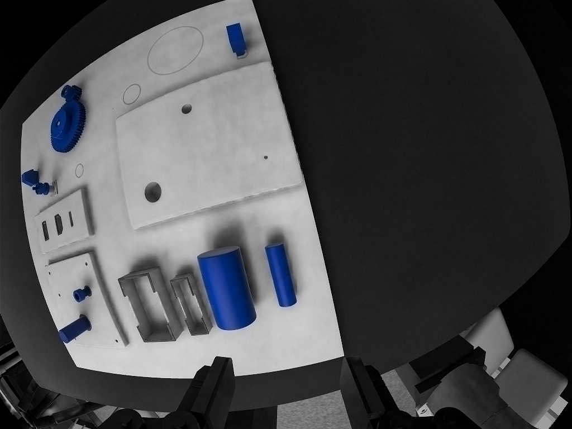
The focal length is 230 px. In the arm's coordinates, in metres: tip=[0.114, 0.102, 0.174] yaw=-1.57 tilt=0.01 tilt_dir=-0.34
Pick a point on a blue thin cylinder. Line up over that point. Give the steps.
Blue thin cylinder: at (277, 276)
Where the gripper would land: (286, 304)
Error right in the picture ~ -0.007 m
Error up in the picture ~ 0.024 m
Picture right, in the arm's axes = (cos(yaw), sin(yaw)) = (cos(-1.57), sin(-1.57)) = (0.001, -1.000)
Picture up, in the arm's axes = (-sin(yaw), cos(yaw)) = (1.000, 0.001)
Move = error right * picture right + error up * picture up = -0.007 * (0.001, -1.000) + 0.024 * (1.000, 0.001) = (0.024, 0.007) m
Target = tip + move = (0.114, 0.102) + (0.024, 0.007) = (0.138, 0.109) m
Distance to move = sqrt(0.024**2 + 0.007**2) = 0.025 m
Lined up to begin with (within 0.02 m)? 0.025 >= 0.02, so no
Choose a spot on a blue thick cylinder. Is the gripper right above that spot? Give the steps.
Blue thick cylinder: at (220, 271)
Where the gripper would land: (286, 304)
Error right in the picture ~ -0.045 m
Error up in the picture ~ 0.033 m
Picture right, in the arm's axes = (cos(yaw), sin(yaw)) = (cos(-1.57), sin(-1.57)) = (0.001, -1.000)
Picture up, in the arm's axes = (-sin(yaw), cos(yaw)) = (1.000, 0.001)
Move = error right * picture right + error up * picture up = -0.045 * (0.001, -1.000) + 0.033 * (1.000, 0.001) = (0.033, 0.045) m
Target = tip + move = (0.114, 0.102) + (0.033, 0.045) = (0.147, 0.147) m
Distance to move = sqrt(0.033**2 + 0.045**2) = 0.056 m
Lined up (within 0.02 m)? 0.056 >= 0.02, so no
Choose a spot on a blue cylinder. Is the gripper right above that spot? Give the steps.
Blue cylinder: at (83, 324)
Where the gripper would land: (286, 304)
Error right in the picture ~ -0.228 m
Error up in the picture ~ -0.053 m
Picture right, in the arm's axes = (cos(yaw), sin(yaw)) = (cos(-1.57), sin(-1.57)) = (0.001, -1.000)
Picture up, in the arm's axes = (-sin(yaw), cos(yaw)) = (1.000, 0.001)
Move = error right * picture right + error up * picture up = -0.228 * (0.001, -1.000) + (-0.053) * (1.000, 0.001) = (-0.053, 0.228) m
Target = tip + move = (0.114, 0.102) + (-0.053, 0.228) = (0.061, 0.330) m
Distance to move = sqrt((-0.053)**2 + 0.228**2) = 0.234 m
Lined up (within 0.02 m)? 0.234 >= 0.02, so no
